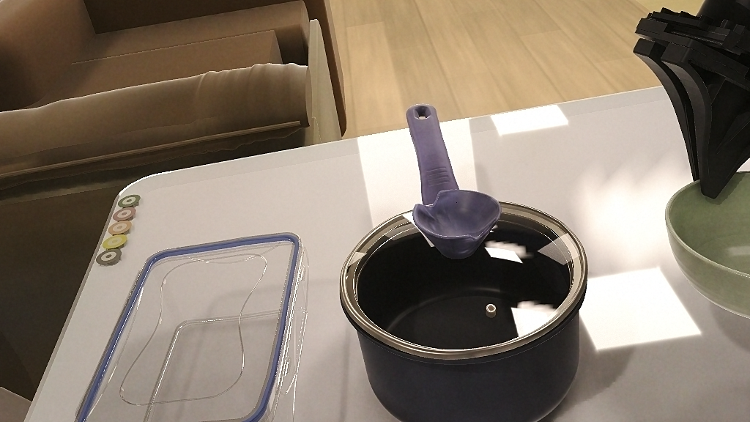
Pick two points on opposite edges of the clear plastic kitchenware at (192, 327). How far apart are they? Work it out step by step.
Actual size ≈ 13.7 cm
Opposite edges: (112, 327), (304, 327)
Size in the image = 304 - 112 = 192 px
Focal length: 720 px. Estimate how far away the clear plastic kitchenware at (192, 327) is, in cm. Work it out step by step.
Distance from the camera = focal length · actual size / size in the image = 720 · 13.7 / 192 = 51.4 cm
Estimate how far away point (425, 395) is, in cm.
45.8
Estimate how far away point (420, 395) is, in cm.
46.1
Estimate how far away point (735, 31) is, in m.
0.42
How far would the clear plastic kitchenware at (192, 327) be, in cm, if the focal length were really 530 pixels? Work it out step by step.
Distance from the camera = focal length · actual size / size in the image = 530 · 13.7 / 192 = 37.8 cm
